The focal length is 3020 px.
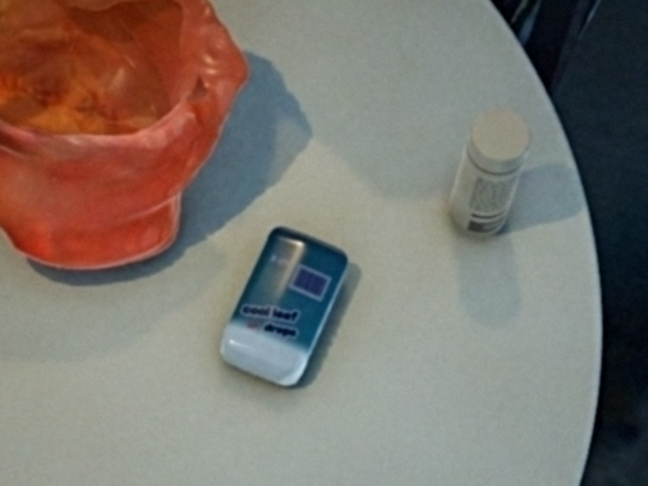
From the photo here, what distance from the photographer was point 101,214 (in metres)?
2.023

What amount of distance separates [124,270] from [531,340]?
0.943ft

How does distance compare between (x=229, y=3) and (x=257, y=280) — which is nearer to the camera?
(x=257, y=280)

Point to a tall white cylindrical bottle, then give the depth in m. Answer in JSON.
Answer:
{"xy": [478, 189], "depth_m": 2.075}

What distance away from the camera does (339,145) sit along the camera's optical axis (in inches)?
85.00

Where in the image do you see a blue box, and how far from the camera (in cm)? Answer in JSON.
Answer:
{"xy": [309, 274], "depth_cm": 207.2}

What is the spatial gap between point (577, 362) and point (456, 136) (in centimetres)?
19.3

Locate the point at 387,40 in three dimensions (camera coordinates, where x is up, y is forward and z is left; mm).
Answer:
(148, 2202, -47)

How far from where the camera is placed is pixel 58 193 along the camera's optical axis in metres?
2.009

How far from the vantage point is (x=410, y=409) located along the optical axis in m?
2.071

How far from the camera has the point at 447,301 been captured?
2111mm

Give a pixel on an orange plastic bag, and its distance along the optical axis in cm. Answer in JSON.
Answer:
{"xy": [83, 92], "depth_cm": 215.3}

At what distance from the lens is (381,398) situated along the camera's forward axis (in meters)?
2.073

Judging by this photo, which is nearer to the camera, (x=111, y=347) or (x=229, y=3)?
(x=111, y=347)

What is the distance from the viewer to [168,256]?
2.106 metres

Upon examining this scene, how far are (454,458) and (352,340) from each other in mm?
110

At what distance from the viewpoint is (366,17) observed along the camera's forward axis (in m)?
2.209

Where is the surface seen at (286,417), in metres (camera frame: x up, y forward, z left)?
(-0.119, 2.060, 0.025)

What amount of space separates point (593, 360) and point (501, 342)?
0.065 m
